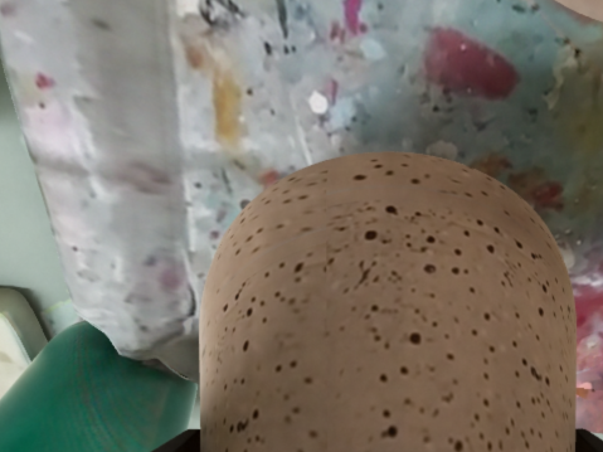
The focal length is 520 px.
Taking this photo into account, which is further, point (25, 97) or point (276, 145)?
point (276, 145)

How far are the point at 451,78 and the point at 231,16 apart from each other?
0.231ft

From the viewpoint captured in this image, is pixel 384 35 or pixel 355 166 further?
pixel 384 35

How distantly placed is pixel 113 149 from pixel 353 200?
0.320 feet

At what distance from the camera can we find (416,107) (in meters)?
0.18

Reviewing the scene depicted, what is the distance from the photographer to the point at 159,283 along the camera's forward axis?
215 mm

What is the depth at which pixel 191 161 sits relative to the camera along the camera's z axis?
0.20 meters

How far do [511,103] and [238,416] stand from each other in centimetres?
14.0

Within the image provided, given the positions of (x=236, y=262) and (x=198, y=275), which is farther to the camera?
(x=198, y=275)

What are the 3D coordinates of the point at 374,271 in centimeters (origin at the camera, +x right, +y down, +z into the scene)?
(1.4, 0.8, 9.4)

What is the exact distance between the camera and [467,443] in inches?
2.82

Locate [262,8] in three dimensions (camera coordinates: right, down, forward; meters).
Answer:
(-0.009, -0.063, 0.169)

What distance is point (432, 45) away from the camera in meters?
0.17

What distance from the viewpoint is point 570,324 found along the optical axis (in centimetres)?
10.7

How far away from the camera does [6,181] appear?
23.1 centimetres

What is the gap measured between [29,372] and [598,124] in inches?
9.31

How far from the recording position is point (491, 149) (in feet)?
0.60

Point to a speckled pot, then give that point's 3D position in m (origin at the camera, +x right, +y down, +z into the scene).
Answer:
(325, 402), at (0.004, 0.028, 0.079)
